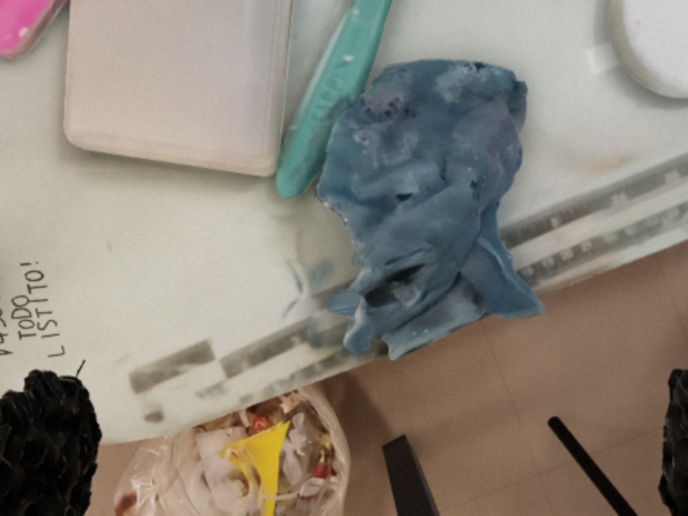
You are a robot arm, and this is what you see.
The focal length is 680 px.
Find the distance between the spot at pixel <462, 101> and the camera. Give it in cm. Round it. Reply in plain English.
Approximately 28 centimeters.
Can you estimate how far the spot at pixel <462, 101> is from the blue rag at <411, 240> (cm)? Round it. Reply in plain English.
approx 7 centimeters
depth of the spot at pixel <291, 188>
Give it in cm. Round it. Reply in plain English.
Depth: 29 centimeters.
